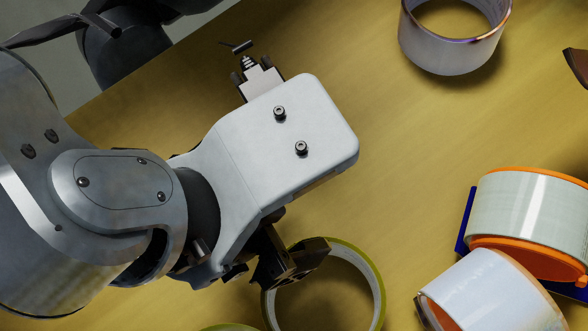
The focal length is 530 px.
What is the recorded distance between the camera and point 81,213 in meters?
0.180

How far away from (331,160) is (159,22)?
1.478 ft

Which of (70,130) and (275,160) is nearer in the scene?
(70,130)

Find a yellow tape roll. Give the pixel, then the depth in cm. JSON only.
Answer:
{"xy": [354, 258], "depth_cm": 38.8}

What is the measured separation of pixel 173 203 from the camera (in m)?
0.215

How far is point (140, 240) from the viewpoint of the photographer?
19.9 cm

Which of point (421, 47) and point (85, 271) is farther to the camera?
point (421, 47)

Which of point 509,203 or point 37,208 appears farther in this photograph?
point 509,203

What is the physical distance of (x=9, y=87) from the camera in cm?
18.8

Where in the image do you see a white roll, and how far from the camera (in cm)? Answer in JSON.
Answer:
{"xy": [438, 58], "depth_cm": 43.7}

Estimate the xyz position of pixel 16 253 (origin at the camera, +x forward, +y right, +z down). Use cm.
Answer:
(17.7, -9.2, 2.9)

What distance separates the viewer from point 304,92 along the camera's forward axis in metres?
0.248

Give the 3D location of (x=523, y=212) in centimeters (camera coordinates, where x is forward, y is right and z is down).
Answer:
(33.6, 14.4, 2.9)

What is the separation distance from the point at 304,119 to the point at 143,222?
0.086m

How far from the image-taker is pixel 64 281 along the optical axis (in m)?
0.184

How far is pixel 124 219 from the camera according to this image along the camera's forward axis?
192 mm

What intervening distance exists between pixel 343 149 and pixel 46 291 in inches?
5.11

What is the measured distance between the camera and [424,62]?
0.453m

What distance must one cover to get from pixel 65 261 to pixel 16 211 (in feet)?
0.073
